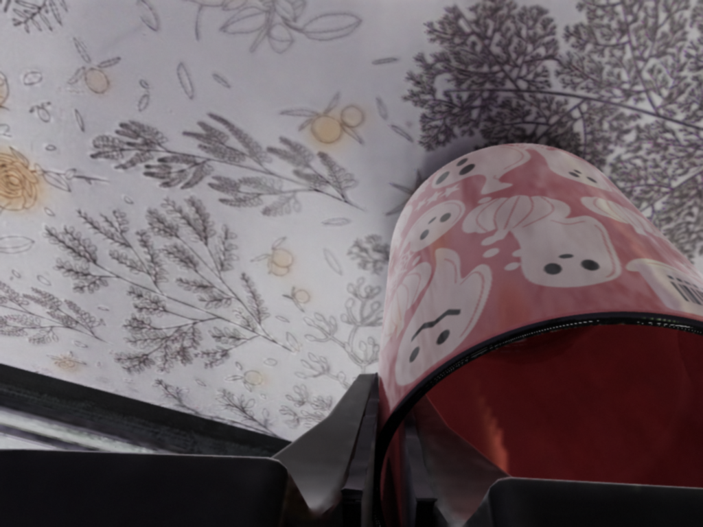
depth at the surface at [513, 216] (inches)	5.3
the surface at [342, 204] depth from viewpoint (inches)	9.2
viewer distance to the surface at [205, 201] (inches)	9.4
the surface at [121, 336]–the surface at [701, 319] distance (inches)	9.9
